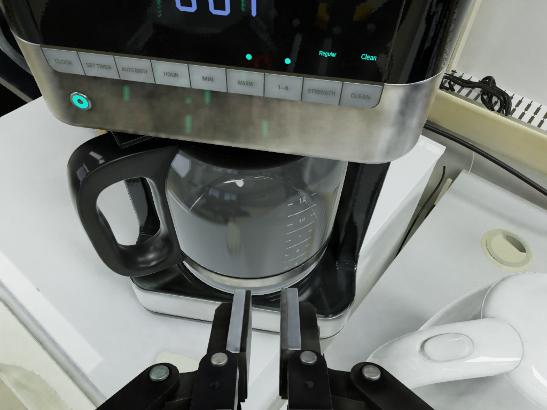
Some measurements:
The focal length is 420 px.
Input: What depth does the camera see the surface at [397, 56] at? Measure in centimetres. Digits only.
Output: 15.9
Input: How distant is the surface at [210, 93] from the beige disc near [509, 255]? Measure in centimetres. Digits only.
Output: 56.2
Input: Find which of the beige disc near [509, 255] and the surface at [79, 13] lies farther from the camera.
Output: beige disc near [509, 255]
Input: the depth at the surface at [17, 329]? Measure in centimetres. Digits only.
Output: 38.2
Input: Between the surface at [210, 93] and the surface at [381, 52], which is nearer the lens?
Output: surface at [381, 52]
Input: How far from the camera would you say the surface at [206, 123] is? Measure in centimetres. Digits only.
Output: 19.9
